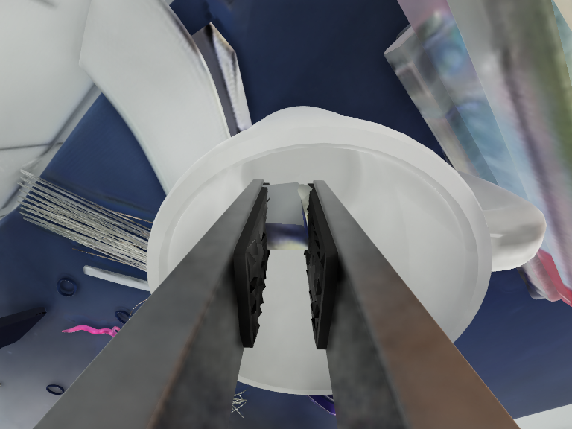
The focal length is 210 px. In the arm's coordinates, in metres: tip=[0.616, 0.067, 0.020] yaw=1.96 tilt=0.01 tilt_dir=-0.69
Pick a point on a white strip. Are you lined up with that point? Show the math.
White strip: at (89, 269)
Where the gripper would land: (290, 170)
Error right in the image ~ -0.171 m
Error up in the image ~ -0.088 m
Image right, in the arm's axes = (cos(yaw), sin(yaw)) = (cos(1.96), sin(1.96)) = (-0.379, 0.925)
Image up, in the arm's axes = (-sin(yaw), cos(yaw)) = (-0.925, -0.379)
Move = error right * image right + error up * image up = -0.171 * (-0.379, 0.925) + (-0.088) * (-0.925, -0.379) = (0.146, -0.125) m
New position = tip + move = (0.616, 0.067) + (0.146, -0.125) = (0.762, -0.058) m
Distance to move = sqrt(0.146**2 + (-0.125)**2) = 0.192 m
Lined up (within 0.02 m)? 0.192 >= 0.02, so no
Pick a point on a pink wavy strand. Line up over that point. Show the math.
Pink wavy strand: at (97, 332)
Where the gripper would land: (290, 170)
Error right in the image ~ -0.200 m
Error up in the image ~ -0.174 m
Image right, in the arm's axes = (cos(yaw), sin(yaw)) = (cos(1.96), sin(1.96)) = (-0.379, 0.925)
Image up, in the arm's axes = (-sin(yaw), cos(yaw)) = (-0.925, -0.379)
Move = error right * image right + error up * image up = -0.200 * (-0.379, 0.925) + (-0.174) * (-0.925, -0.379) = (0.237, -0.119) m
New position = tip + move = (0.616, 0.067) + (0.237, -0.119) = (0.853, -0.052) m
Distance to move = sqrt(0.237**2 + (-0.119)**2) = 0.265 m
Lined up already (within 0.02 m)? 0.265 >= 0.02, so no
